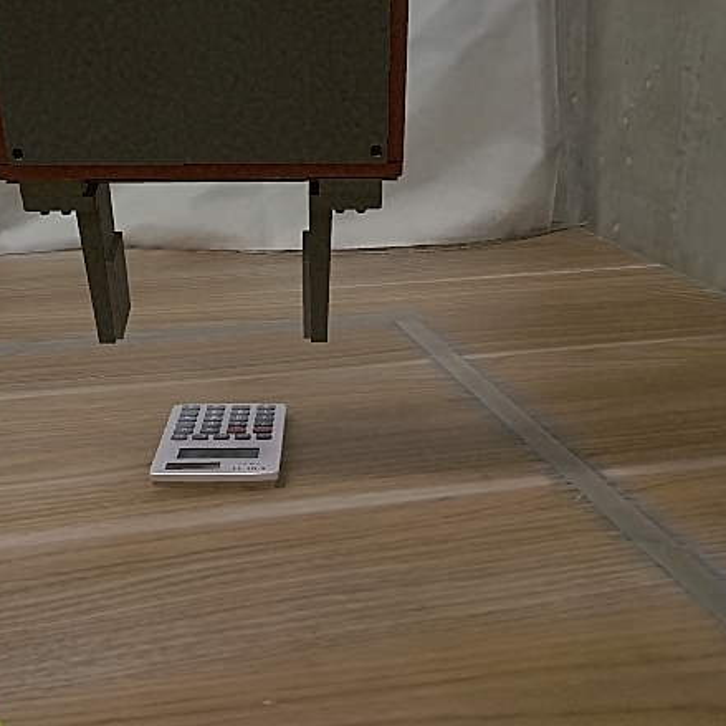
At what distance from the camera does the spot at pixel (315, 639) appear? Use centimeters.

39.7

Based on this photo, what's the distance between the white pocket calculator at pixel (248, 447) and the spot at pixel (366, 425)? Use centimeters.

6.9

Which is farther away in this picture, the spot at pixel (133, 619) or the white pocket calculator at pixel (248, 447)?

white pocket calculator at pixel (248, 447)

Tell me the distance between the spot at pixel (579, 93) and the spot at pixel (62, 496). Use centimeters.

67.4

How much farther from the camera is the spot at pixel (579, 93) than the spot at pixel (366, 425)? Use centimeters.

45.0

Estimate the camera's range to the spot at pixel (306, 81). Use centimeters.

42.7

